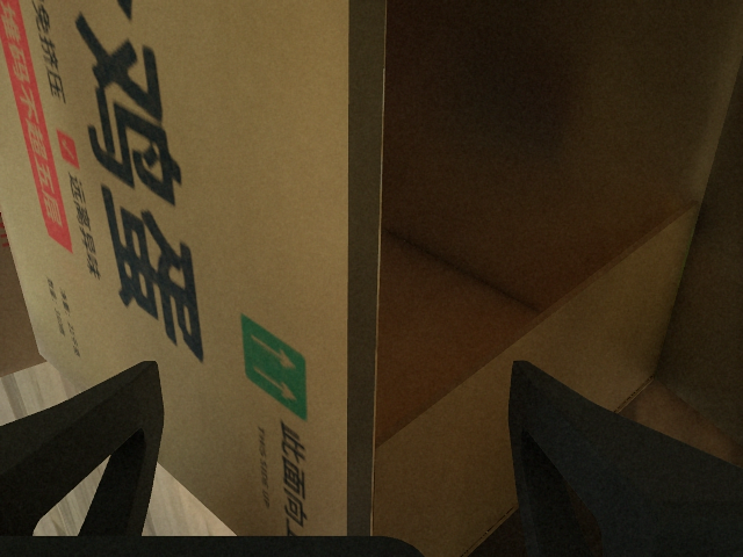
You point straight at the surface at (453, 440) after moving 4.7 cm to the right and 17.2 cm down.
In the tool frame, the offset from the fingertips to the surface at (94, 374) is 17.5 cm to the left, 22.6 cm down and 33.3 cm forward.
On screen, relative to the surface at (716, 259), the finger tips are lower.
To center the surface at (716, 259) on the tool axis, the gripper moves 22.5 cm to the right and 14.9 cm down.
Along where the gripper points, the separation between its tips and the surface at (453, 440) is 19.7 cm.
